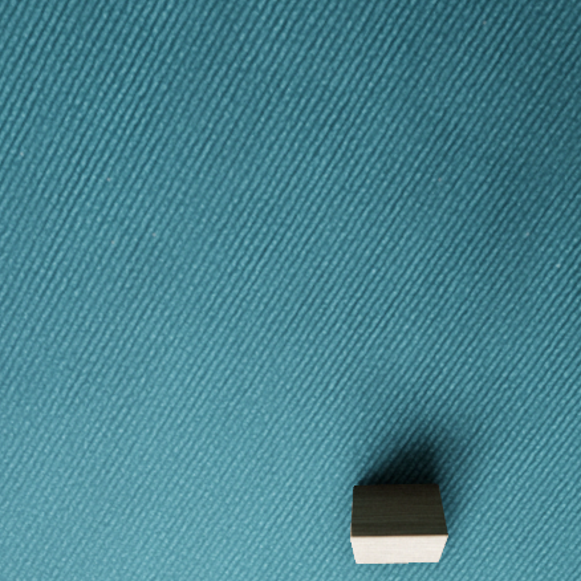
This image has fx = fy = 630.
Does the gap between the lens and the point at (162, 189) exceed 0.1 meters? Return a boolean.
true
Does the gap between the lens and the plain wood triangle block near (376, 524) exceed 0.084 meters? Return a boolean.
true
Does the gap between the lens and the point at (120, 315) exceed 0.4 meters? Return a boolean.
false
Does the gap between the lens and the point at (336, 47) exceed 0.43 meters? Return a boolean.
false
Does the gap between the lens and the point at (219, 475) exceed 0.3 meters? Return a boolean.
false
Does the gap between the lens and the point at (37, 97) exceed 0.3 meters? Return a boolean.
false
